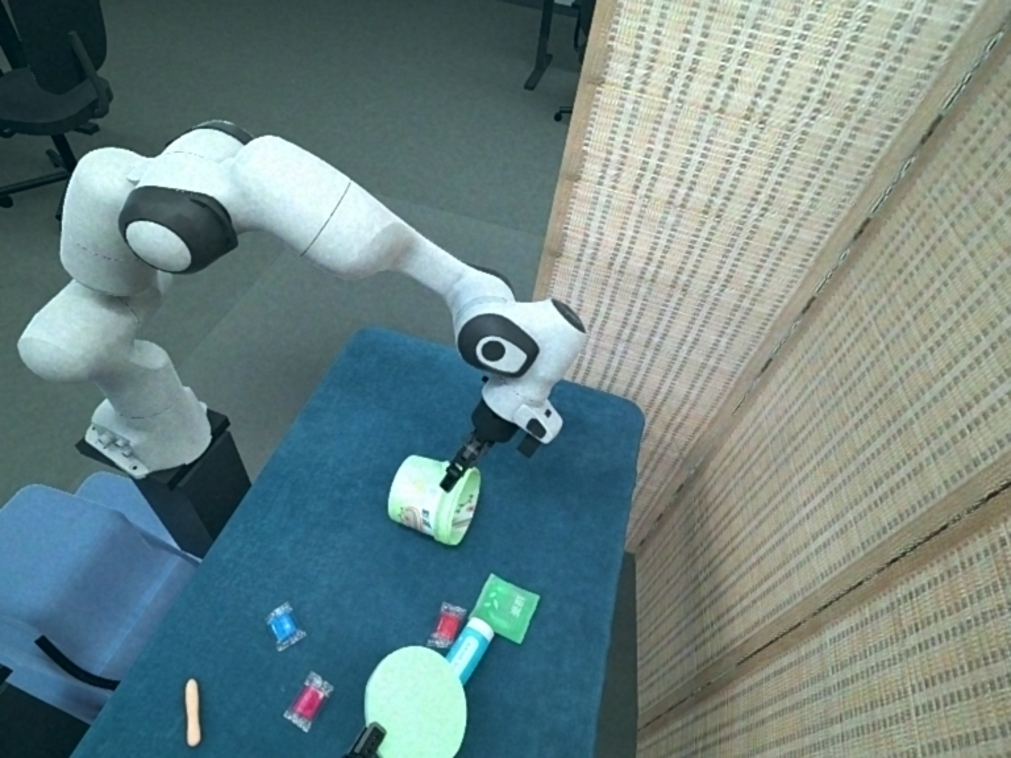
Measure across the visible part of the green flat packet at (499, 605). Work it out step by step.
Real span: about 9.2 cm
Edges: (480, 596), (529, 619)
Span in pixels = sqrt((529 - 480)^2 + (619 - 596)^2) = 54 px
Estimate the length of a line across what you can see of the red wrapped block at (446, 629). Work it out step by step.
Real span: about 6.8 cm
Edges: (440, 647), (455, 606)
Span in pixels = sqrt((455 - 440)^2 + (647 - 606)^2) = 44 px
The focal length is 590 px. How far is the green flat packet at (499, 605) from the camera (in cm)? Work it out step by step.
Distance = focal length * real span / span in pixels = 590 * 9.2 / 54 = 100.5 cm
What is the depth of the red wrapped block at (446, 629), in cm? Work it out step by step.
Distance = focal length * real span / span in pixels = 590 * 6.8 / 44 = 91.2 cm
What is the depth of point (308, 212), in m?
0.648
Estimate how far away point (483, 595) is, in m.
1.020
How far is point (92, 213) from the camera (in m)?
0.679
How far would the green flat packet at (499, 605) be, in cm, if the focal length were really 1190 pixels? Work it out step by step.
Distance = focal length * real span / span in pixels = 1190 * 9.2 / 54 = 202.7 cm
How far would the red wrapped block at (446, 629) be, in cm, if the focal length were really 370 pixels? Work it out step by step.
Distance = focal length * real span / span in pixels = 370 * 6.8 / 44 = 57.2 cm
